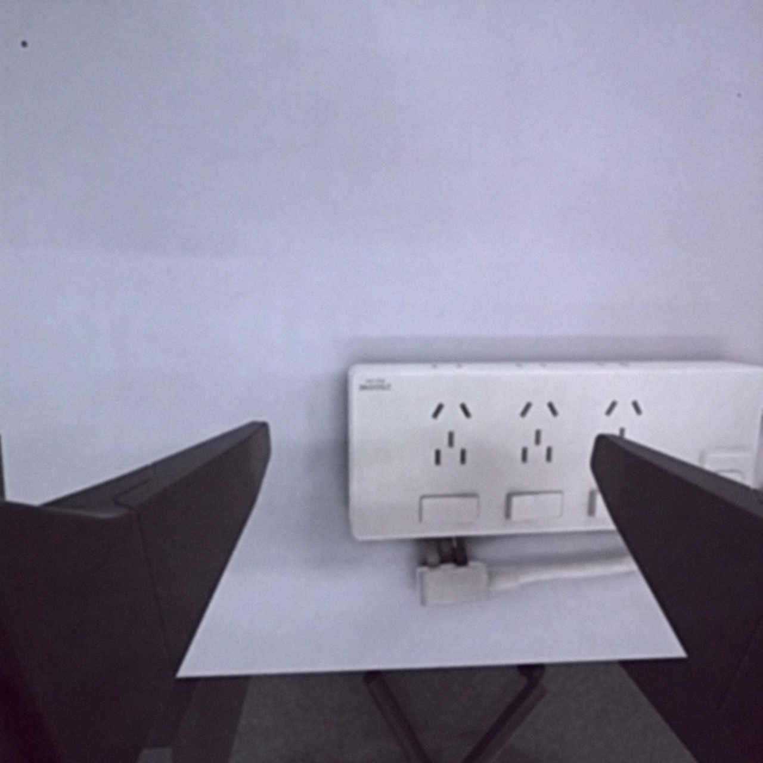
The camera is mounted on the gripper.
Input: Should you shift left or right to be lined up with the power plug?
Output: Right.
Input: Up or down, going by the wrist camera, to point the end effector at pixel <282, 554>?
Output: Down.
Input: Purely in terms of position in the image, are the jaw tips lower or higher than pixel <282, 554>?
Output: Higher.
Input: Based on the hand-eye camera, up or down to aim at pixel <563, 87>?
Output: Up.
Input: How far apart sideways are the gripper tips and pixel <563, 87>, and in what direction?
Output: Right by 7.1 centimetres.
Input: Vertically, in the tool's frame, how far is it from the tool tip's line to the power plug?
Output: Down by 10.7 centimetres.
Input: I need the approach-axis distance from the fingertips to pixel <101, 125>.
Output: 11.7 centimetres.
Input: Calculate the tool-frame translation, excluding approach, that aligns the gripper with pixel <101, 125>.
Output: Left by 14.6 centimetres and up by 9.8 centimetres.
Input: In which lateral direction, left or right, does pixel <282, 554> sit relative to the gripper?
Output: Left.
